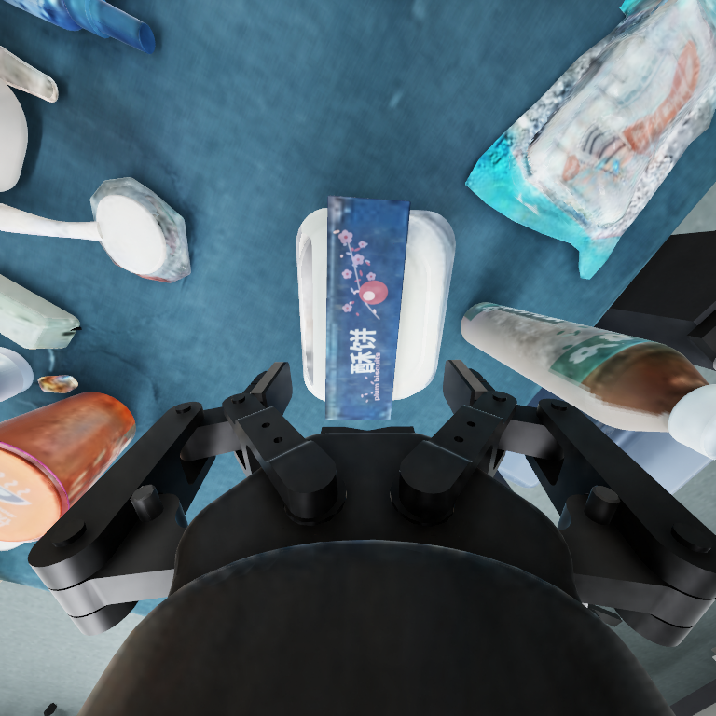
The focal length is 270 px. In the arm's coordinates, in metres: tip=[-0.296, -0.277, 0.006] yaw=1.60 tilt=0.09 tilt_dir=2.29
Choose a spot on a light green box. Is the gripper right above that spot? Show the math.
Light green box: at (26, 317)
Where the gripper would land: (360, 341)
Gap right in the image ~ -0.337 m
Gap up in the image ~ 0.016 m
Image right, in the arm's axes = (cos(yaw), sin(yaw)) = (cos(1.60), sin(1.60)) = (-0.029, 1.000)
Image up, in the arm's axes = (-sin(yaw), cos(yaw)) = (-1.000, -0.029)
Move = gap right * image right + gap up * image up = -0.337 * (-0.029, 1.000) + 0.016 * (-1.000, -0.029) = (-0.006, -0.337) m
New position = tip + move = (-0.296, -0.277) + (-0.006, -0.337) = (-0.302, -0.614) m
Distance to move = sqrt((-0.006)**2 + (-0.337)**2) = 0.337 m
Lined up (within 0.02 m)? 0.337 >= 0.02, so no
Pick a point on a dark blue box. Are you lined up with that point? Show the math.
Dark blue box: at (361, 286)
Where the gripper would land: (360, 341)
Gap right in the image ~ 0.001 m
Gap up in the image ~ 0.043 m
Image right, in the arm's axes = (cos(yaw), sin(yaw)) = (cos(1.60), sin(1.60)) = (-0.029, 1.000)
Image up, in the arm's axes = (-sin(yaw), cos(yaw)) = (-1.000, -0.029)
Move = gap right * image right + gap up * image up = 0.001 * (-0.029, 1.000) + 0.043 * (-1.000, -0.029) = (-0.043, 0.000) m
New position = tip + move = (-0.296, -0.277) + (-0.043, 0.000) = (-0.339, -0.277) m
Distance to move = sqrt((-0.043)**2 + 0.000**2) = 0.043 m
Lined up (within 0.02 m)? 0.043 >= 0.02, so no
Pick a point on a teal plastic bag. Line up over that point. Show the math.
Teal plastic bag: at (529, 175)
Where the gripper would land: (360, 341)
Gap right in the image ~ 0.167 m
Gap up in the image ~ 0.135 m
Image right, in the arm's axes = (cos(yaw), sin(yaw)) = (cos(1.60), sin(1.60)) = (-0.029, 1.000)
Image up, in the arm's axes = (-sin(yaw), cos(yaw)) = (-1.000, -0.029)
Move = gap right * image right + gap up * image up = 0.167 * (-0.029, 1.000) + 0.135 * (-1.000, -0.029) = (-0.140, 0.163) m
New position = tip + move = (-0.296, -0.277) + (-0.140, 0.163) = (-0.436, -0.114) m
Distance to move = sqrt((-0.140)**2 + 0.163**2) = 0.215 m
Lined up before moving (within 0.02 m)? 0.215 >= 0.02, so no
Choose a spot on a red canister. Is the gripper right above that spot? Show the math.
Red canister: at (47, 435)
Where the gripper would land: (360, 341)
Gap right in the image ~ -0.294 m
Gap up in the image ~ -0.086 m
Image right, in the arm's axes = (cos(yaw), sin(yaw)) = (cos(1.60), sin(1.60)) = (-0.029, 1.000)
Image up, in the arm's axes = (-sin(yaw), cos(yaw)) = (-1.000, -0.029)
Move = gap right * image right + gap up * image up = -0.294 * (-0.029, 1.000) + (-0.086) * (-1.000, -0.029) = (0.095, -0.292) m
New position = tip + move = (-0.296, -0.277) + (0.095, -0.292) = (-0.201, -0.569) m
Distance to move = sqrt(0.095**2 + (-0.292)**2) = 0.307 m
Lined up (within 0.02 m)? 0.307 >= 0.02, so no
